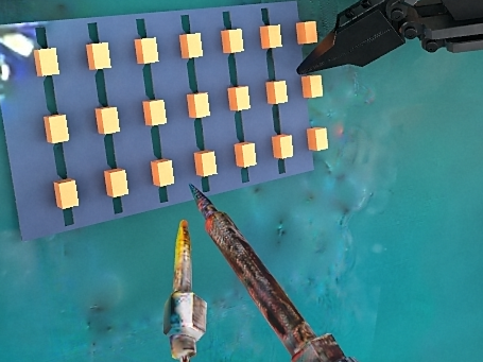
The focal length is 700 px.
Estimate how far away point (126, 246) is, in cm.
34.5
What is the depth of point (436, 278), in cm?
46.8
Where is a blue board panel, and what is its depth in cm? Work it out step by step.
Position in the image: (222, 160)
Edges: (5, 133), (321, 83)
Span in pixels = √((321 - 5)² + (133 - 83)²) = 320 px
Actual span ≈ 16.7 cm
Depth = focal length × actual span / span in pixels = 700 × 16.7 / 320 = 36.5 cm
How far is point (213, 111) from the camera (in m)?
0.365
